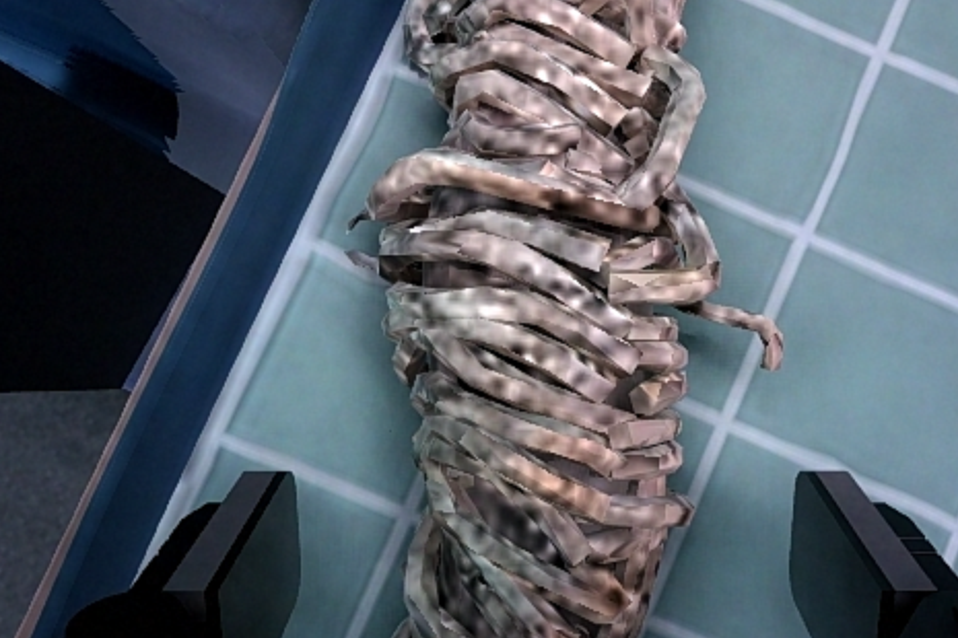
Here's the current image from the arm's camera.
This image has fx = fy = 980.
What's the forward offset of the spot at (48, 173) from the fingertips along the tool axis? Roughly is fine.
28 cm
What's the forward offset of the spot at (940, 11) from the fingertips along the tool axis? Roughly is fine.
6 cm
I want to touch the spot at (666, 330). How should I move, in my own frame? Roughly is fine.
2 cm right, 3 cm up, 1 cm forward
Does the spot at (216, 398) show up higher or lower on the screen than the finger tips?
higher
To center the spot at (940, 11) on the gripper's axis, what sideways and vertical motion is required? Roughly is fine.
8 cm right, 8 cm up
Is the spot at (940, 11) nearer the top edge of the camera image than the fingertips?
yes
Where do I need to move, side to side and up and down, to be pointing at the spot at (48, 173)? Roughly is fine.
21 cm left, 2 cm up
